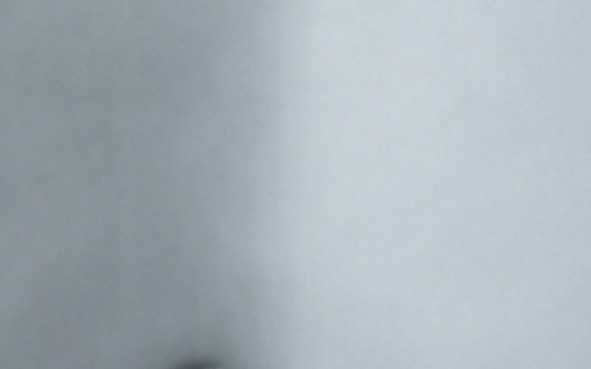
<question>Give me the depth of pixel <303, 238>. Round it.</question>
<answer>About 0.22 metres.</answer>
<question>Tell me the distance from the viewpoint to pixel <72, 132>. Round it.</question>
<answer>Approximately 0.21 metres.</answer>
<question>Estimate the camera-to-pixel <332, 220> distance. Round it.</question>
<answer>Approximately 0.22 metres.</answer>
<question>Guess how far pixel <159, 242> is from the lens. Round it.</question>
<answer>Estimated at 0.22 metres.</answer>
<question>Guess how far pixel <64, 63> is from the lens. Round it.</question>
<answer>Close to 0.21 metres.</answer>
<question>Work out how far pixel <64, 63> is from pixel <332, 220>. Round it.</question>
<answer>Roughly 0.04 metres.</answer>
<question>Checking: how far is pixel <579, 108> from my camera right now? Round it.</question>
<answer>Maybe 0.22 metres.</answer>
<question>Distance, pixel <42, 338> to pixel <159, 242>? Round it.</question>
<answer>I get 0.02 metres.</answer>
